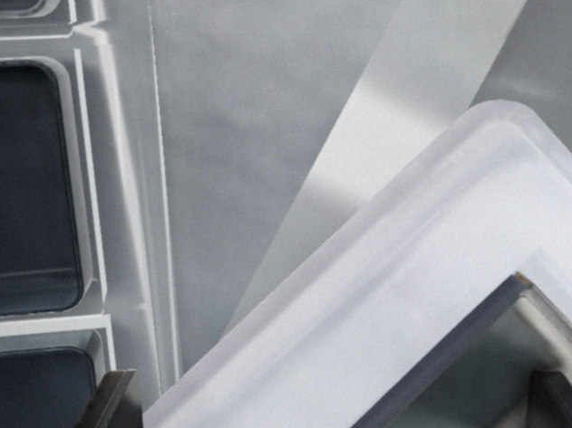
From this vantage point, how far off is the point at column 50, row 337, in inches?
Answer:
Roughly 8 in from the viewpoint.
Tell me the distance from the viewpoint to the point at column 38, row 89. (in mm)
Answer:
I'd estimate 194 mm.
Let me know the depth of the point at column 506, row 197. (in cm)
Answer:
Estimated at 15 cm.
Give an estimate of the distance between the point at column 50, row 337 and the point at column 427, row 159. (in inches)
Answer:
I get 5 in.
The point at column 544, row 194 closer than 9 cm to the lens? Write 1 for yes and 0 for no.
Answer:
0
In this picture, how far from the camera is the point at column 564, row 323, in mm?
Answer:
About 152 mm from the camera.
